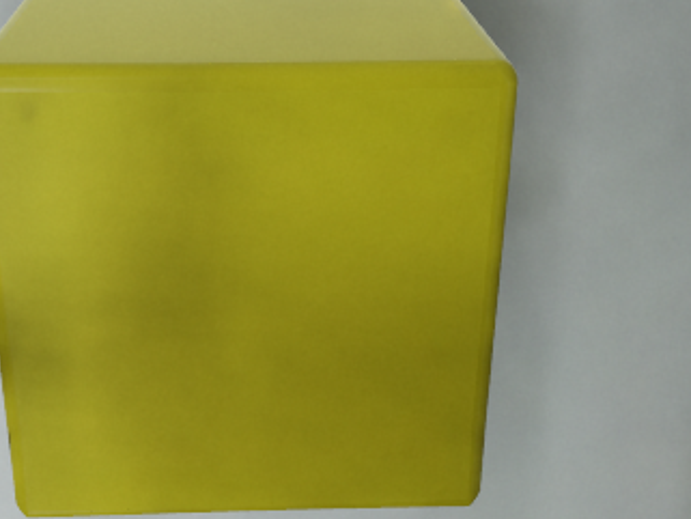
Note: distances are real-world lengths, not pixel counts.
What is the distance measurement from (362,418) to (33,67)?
47mm

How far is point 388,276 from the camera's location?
0.334 feet

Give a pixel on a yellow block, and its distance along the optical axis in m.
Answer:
(199, 278), 0.100 m

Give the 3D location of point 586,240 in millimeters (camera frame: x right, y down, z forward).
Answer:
(35, -3, 157)

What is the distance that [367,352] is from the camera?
0.346ft

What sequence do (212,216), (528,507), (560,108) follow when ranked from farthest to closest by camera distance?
(528,507), (560,108), (212,216)

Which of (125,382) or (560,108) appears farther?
(560,108)

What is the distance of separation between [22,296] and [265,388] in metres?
0.026

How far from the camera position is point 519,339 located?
0.164 meters

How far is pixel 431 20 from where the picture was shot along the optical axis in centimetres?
10.7

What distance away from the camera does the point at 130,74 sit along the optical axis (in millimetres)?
91

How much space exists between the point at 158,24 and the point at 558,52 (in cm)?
6.2

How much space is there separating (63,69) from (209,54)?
13mm

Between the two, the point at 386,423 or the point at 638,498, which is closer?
the point at 386,423

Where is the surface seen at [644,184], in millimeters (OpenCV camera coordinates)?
(43, -11, 154)

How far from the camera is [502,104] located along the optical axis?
0.095m

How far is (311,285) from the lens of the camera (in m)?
0.101

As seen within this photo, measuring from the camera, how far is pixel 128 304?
0.101 metres
